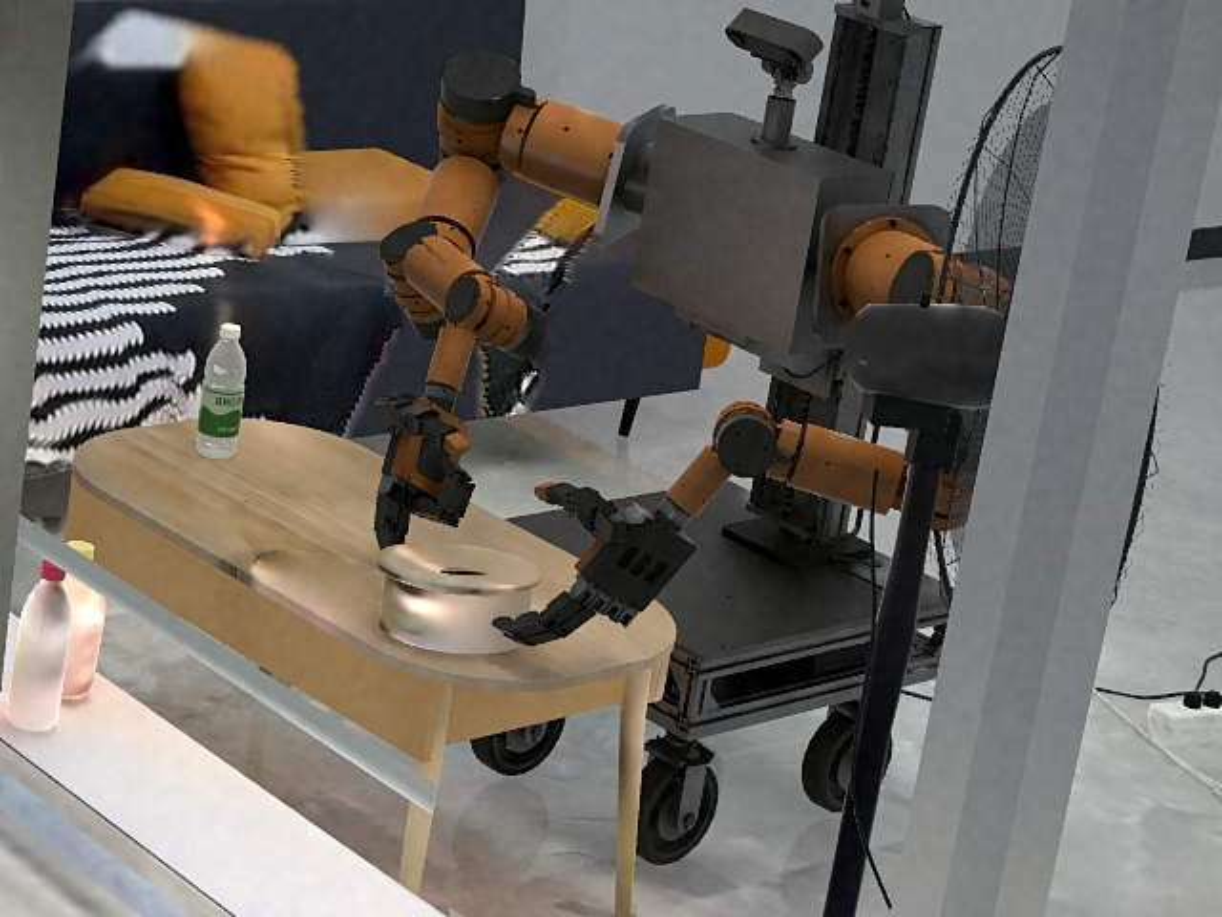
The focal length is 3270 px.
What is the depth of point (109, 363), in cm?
574.3
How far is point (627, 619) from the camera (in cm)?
436.6
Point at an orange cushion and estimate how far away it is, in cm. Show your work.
Location: (226, 234)
Endpoints: (87, 188), (278, 239)
Size in pixels = sqrt((278 - 87)^2 + (239 - 188)^2) = 198 px
Physical size ≈ 37.3 cm
Depth = focal length * physical size / size in pixels = 3270 * 37.3 / 198 = 616.0 cm
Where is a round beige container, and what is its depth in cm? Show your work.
Location: (472, 633)
Endpoints: (452, 653), (457, 594)
Size in pixels = sqrt((457 - 452)^2 + (653 - 594)^2) = 59 px
Physical size ≈ 8.1 cm
Depth = focal length * physical size / size in pixels = 3270 * 8.1 / 59 = 448.9 cm
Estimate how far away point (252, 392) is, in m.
6.004
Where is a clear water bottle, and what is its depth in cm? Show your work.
Location: (220, 363)
Endpoints: (214, 458), (229, 338)
Size in pixels = sqrt((229 - 214)^2 + (458 - 338)^2) = 121 px
Physical size ≈ 18.5 cm
Depth = focal length * physical size / size in pixels = 3270 * 18.5 / 121 = 500.0 cm
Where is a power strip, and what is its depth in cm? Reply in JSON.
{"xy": [1209, 709], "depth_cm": 581.8}
